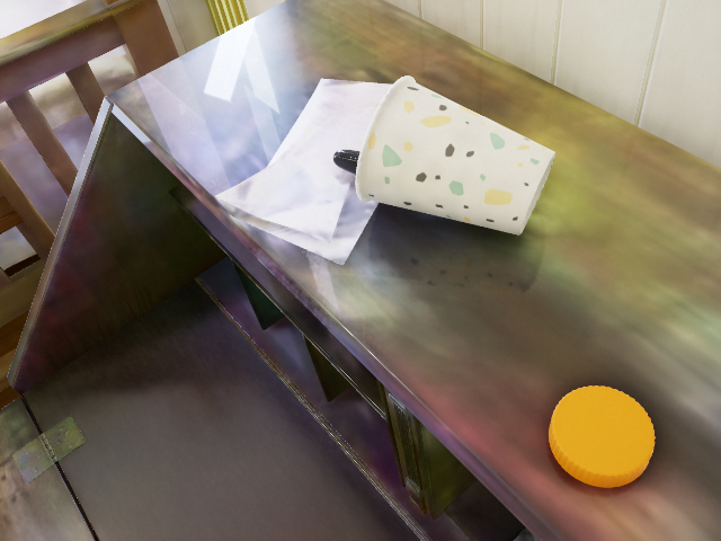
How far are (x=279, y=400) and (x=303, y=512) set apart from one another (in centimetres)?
11.9

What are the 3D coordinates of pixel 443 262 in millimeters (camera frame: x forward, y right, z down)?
(437, 55, -6)

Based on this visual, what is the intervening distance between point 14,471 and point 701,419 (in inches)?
24.90

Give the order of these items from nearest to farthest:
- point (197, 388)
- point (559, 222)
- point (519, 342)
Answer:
point (519, 342) < point (559, 222) < point (197, 388)

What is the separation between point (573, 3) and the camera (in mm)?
498

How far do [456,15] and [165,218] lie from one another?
1.199 ft

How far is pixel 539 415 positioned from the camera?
36.1 centimetres

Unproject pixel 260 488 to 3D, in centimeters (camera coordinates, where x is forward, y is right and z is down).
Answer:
(62.2, -9.4, 20.5)

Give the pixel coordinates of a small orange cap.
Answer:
[623, 442]

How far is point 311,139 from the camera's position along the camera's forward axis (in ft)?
1.726

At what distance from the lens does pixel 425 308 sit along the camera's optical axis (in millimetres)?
416

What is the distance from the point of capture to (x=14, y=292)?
1.216 m

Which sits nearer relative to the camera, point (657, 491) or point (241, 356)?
point (657, 491)

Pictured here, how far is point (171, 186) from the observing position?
69.9 centimetres

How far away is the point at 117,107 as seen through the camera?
60.3 centimetres

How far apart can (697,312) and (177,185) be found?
51.6 cm

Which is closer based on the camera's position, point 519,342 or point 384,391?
point 519,342

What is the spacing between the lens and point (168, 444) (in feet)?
2.177

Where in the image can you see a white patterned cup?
[482,189]
